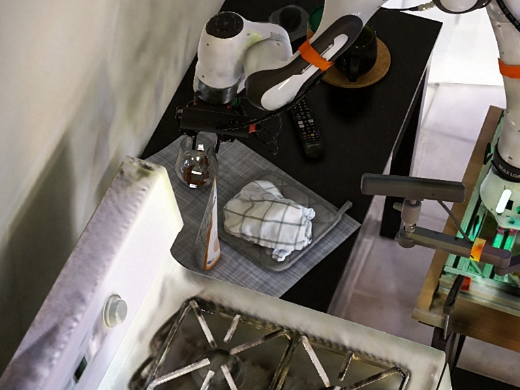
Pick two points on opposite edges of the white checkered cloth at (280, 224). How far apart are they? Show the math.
Actual size ≈ 18.3 cm
Edges: (231, 199), (311, 241)
Size in the image = √((311 - 231)² + (241 - 199)²) = 90 px
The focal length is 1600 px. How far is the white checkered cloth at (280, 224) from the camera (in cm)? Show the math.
Depth = focal length × actual size / size in the image = 1600 × 18.3 / 90 = 325.3 cm
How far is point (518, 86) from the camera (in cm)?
297.7
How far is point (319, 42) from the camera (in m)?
2.90
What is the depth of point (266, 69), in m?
2.96
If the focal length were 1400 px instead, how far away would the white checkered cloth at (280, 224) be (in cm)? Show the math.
Depth = focal length × actual size / size in the image = 1400 × 18.3 / 90 = 284.7 cm
